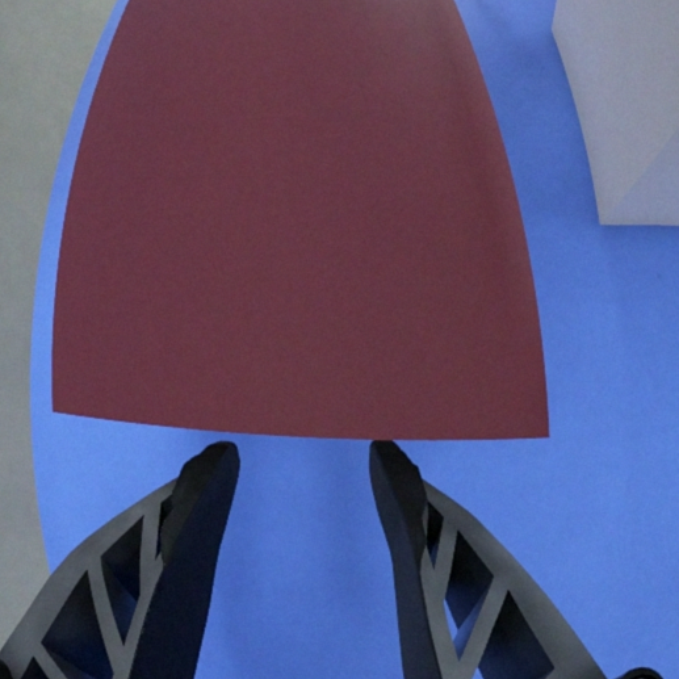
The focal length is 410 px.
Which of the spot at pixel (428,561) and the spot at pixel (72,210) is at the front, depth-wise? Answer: spot at pixel (428,561)
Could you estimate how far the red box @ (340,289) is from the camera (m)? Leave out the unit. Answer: 0.056
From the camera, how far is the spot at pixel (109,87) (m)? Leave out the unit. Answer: 0.078
